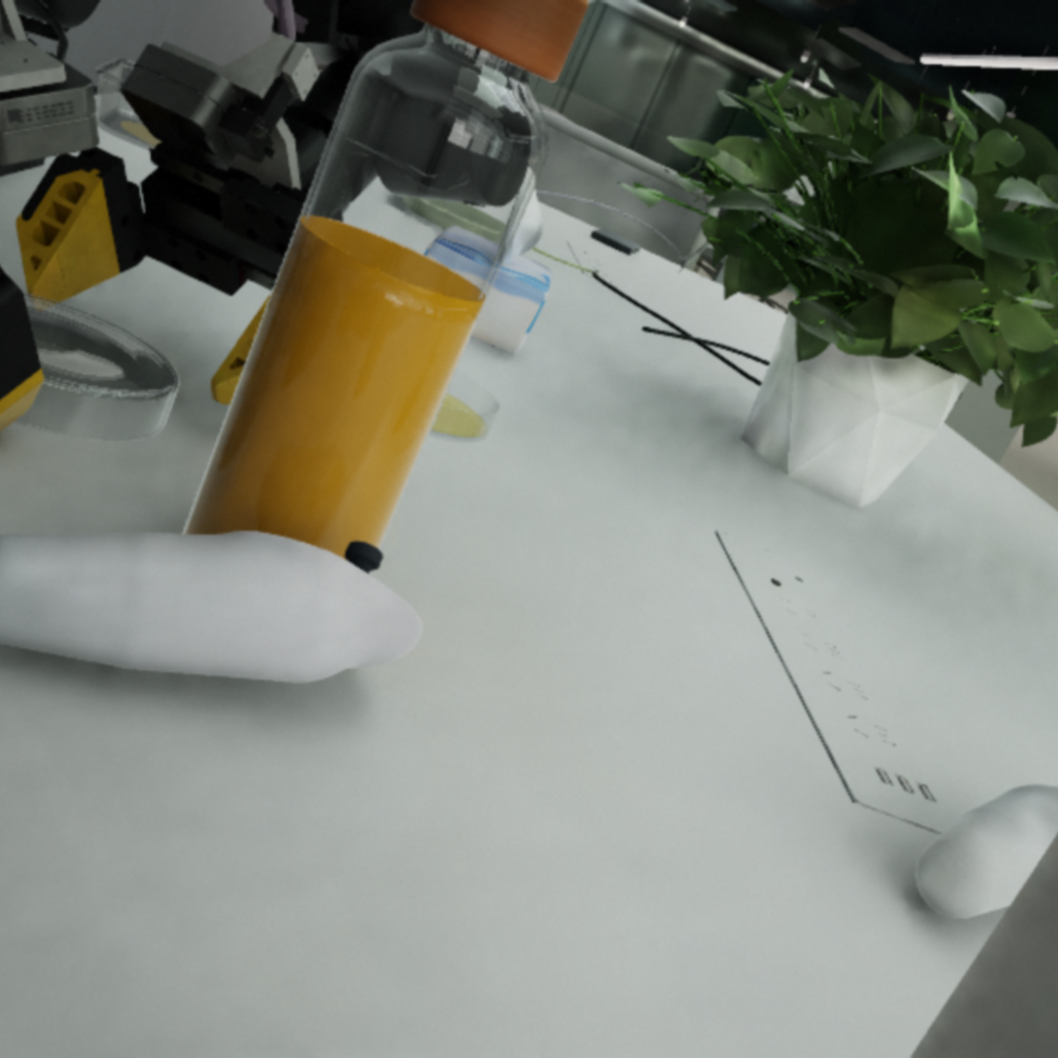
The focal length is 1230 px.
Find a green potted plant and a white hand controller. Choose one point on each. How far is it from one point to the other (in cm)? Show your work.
Green potted plant: at (875, 276), depth ≈ 81.0 cm
White hand controller: at (340, 608), depth ≈ 34.9 cm
Offset in the image plane ≈ 33.4 cm
Depth offset = 81.0 - 34.9 = 46.1 cm
Straight-line distance = √(offset in the image plane² + depth offset²) = √(33.4² + 46.1²) = 56.9 cm
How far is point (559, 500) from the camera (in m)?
0.674
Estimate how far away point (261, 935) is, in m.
0.279
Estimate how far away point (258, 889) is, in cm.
29.2
